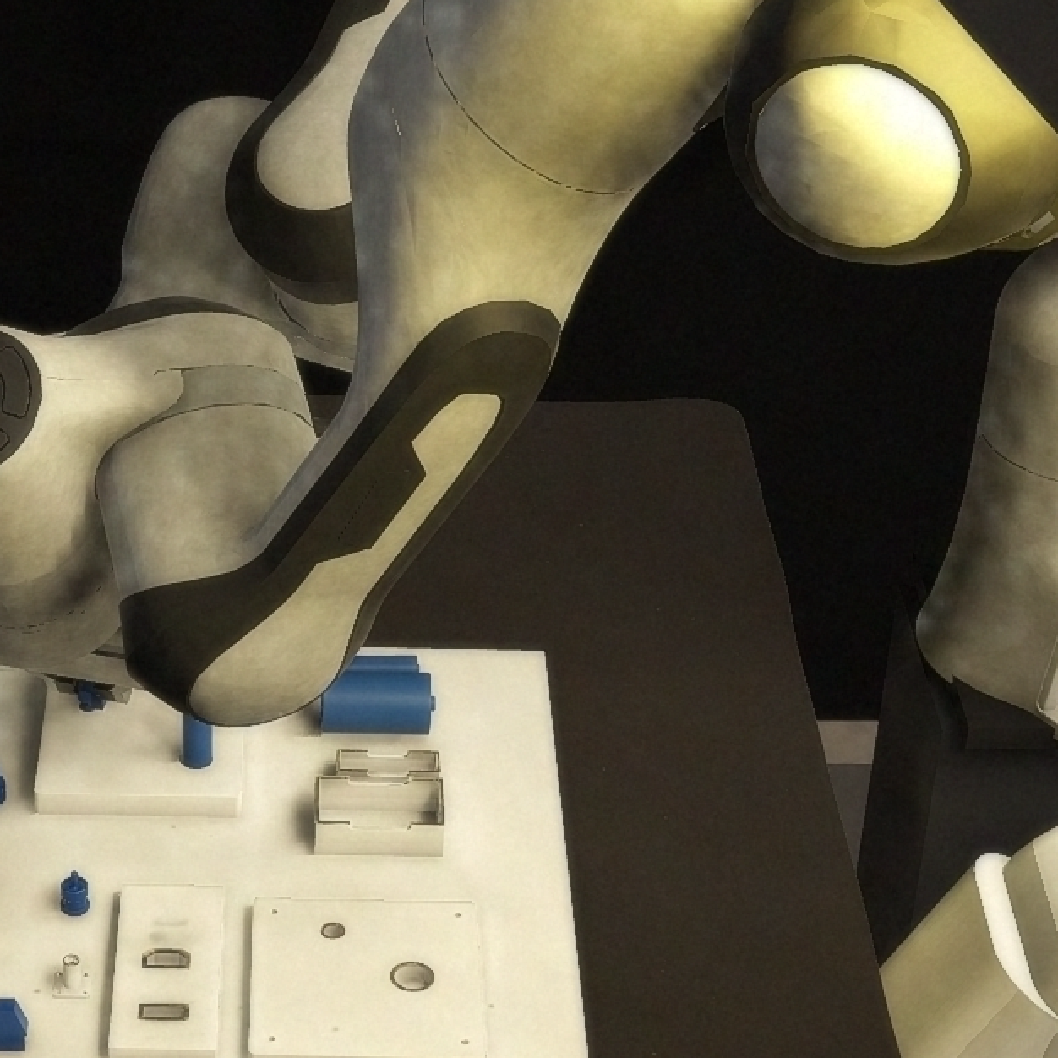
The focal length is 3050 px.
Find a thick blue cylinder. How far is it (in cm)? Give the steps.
Location: (374, 707)
Endpoints: (321, 703), (436, 703)
Size in pixels = 436 − 321 = 115 px
Actual size ≈ 6.2 cm
Distance = focal length × actual size / size in pixels = 3050 × 6.2 / 115 = 164.4 cm
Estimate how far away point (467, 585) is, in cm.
176.6
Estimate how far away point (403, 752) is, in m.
1.619
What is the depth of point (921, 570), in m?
1.768
